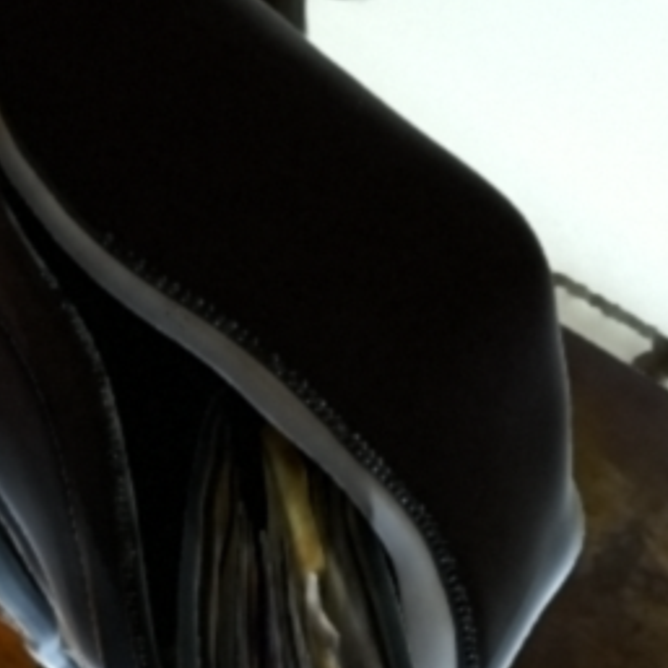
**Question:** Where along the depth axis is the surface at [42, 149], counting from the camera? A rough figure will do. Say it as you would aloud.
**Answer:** Four inches.

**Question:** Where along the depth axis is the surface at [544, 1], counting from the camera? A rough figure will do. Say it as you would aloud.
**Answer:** Nine inches.

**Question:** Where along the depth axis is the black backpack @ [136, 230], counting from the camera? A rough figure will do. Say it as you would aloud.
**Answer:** Four inches.

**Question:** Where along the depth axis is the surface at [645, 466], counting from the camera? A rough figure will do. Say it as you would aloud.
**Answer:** Eighteen inches.

